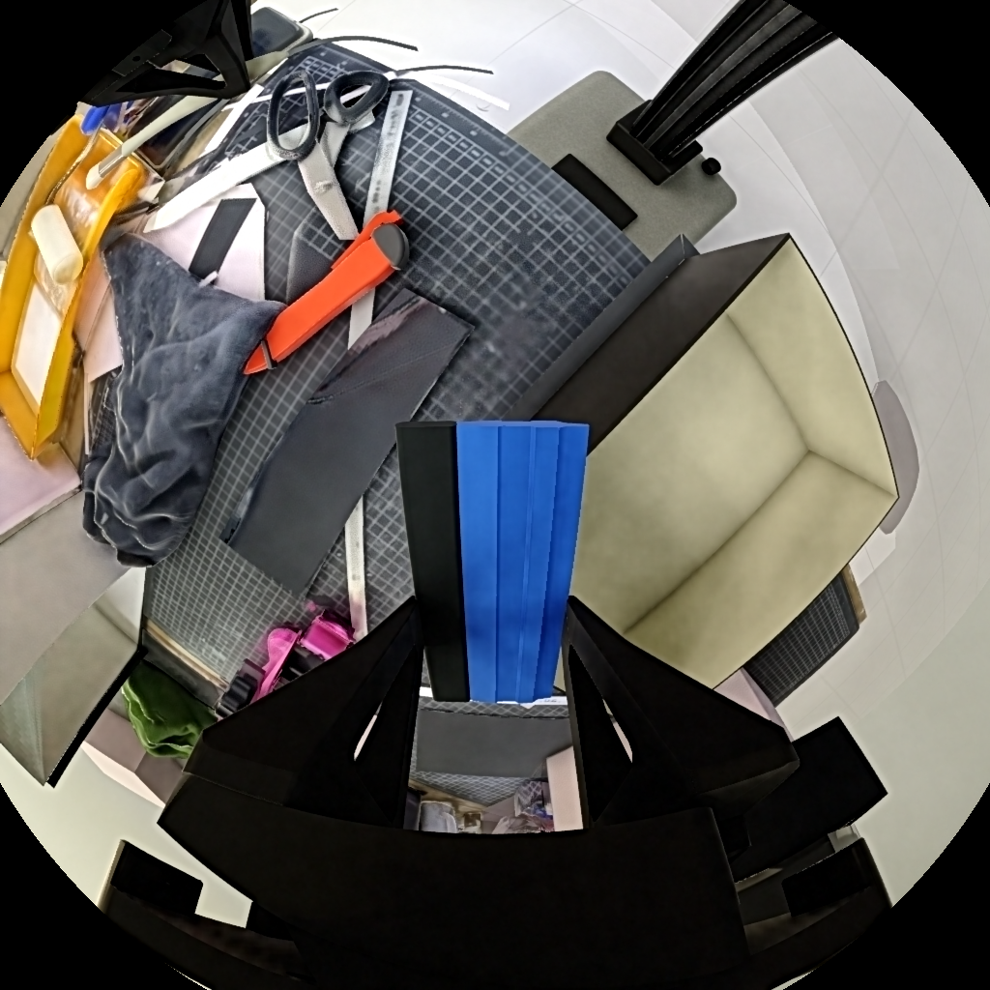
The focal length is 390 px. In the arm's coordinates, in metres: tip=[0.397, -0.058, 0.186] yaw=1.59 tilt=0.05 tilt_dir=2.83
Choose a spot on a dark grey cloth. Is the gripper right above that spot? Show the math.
Dark grey cloth: pixel (134, 469)
Spot straight below the gripper: (488, 454)
Gap right in the image ≈ -0.268 m
Gap up in the image ≈ 0.010 m, after correcting for the viewing angle (in raw pixels, the point is below the landing spot)
Image right, in the arm's axes = (cos(yaw), sin(yaw)) = (cos(1.59), sin(1.59)) = (-0.019, 1.000)
Image up, in the arm's axes = (-sin(yaw), cos(yaw)) = (-1.000, -0.019)
Move = gap right · image right + gap up · image up = -0.268 · (-0.019, 1.000) + 0.010 · (-1.000, -0.019) = (-0.005, -0.268) m
Target = tip + move = (0.397, -0.058) + (-0.005, -0.268) = (0.392, -0.326) m
Distance to move = √((-0.005)² + (-0.268)²) = 0.268 m
Lined up (within 0.02 m)? 0.268 ≥ 0.02, so no
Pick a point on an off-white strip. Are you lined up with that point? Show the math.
Off-white strip: pixel (229, 171)
Spot straight below the gripper: (488, 454)
Gap right in the image ≈ -0.185 m
Gap up in the image ≈ 0.220 m
Image right, in the arm's axes = (cos(yaw), sin(yaw)) = (cos(1.59), sin(1.59)) = (-0.019, 1.000)
Image up, in the arm's axes = (-sin(yaw), cos(yaw)) = (-1.000, -0.019)
Move = gap right · image right + gap up · image up = -0.185 · (-0.019, 1.000) + 0.220 · (-1.000, -0.019) = (-0.216, -0.189) m
Target = tip + move = (0.397, -0.058) + (-0.216, -0.189) = (0.181, -0.247) m
Distance to move = √((-0.216)² + (-0.189)²) = 0.287 m
Lined up (within 0.02 m)? 0.287 ≥ 0.02, so no
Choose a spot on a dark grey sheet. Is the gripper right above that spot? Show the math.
Dark grey sheet: pixel (299, 540)
Spot straight below the gripper: (488, 454)
Gap right in the image ≈ -0.148 m
Gap up in the image ≈ -0.067 m
Image right, in the arm's axes = (cos(yaw), sin(yaw)) = (cos(1.59), sin(1.59)) = (-0.019, 1.000)
Image up, in the arm's axes = (-sin(yaw), cos(yaw)) = (-1.000, -0.019)
Move = gap right · image right + gap up · image up = -0.148 · (-0.019, 1.000) + (-0.067) · (-1.000, -0.019) = (0.070, -0.147) m
Target = tip + move = (0.397, -0.058) + (0.070, -0.147) = (0.467, -0.205) m
Distance to move = √(0.070² + (-0.147)²) = 0.163 m
Lined up (within 0.02 m)? 0.163 ≥ 0.02, so no
